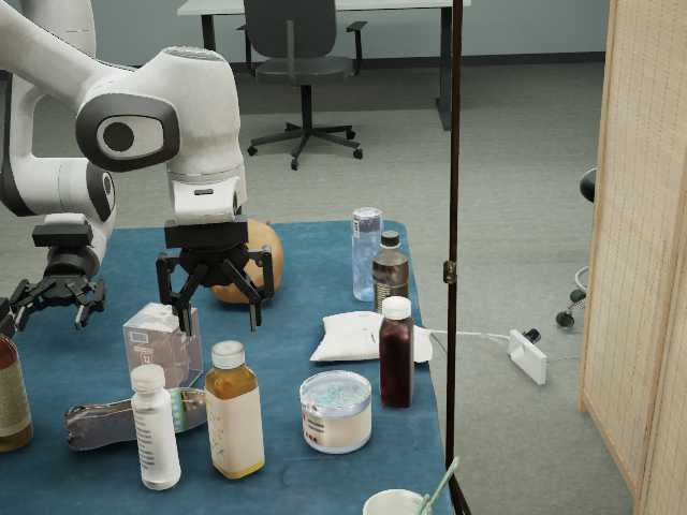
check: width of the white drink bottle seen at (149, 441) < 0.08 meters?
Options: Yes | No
Yes
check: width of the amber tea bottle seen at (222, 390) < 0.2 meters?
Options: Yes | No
Yes
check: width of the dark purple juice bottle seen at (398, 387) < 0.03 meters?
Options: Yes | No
No
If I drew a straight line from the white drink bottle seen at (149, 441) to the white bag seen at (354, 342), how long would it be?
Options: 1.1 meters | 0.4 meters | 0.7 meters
0.4 meters
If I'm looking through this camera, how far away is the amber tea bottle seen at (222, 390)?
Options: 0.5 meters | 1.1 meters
1.1 meters
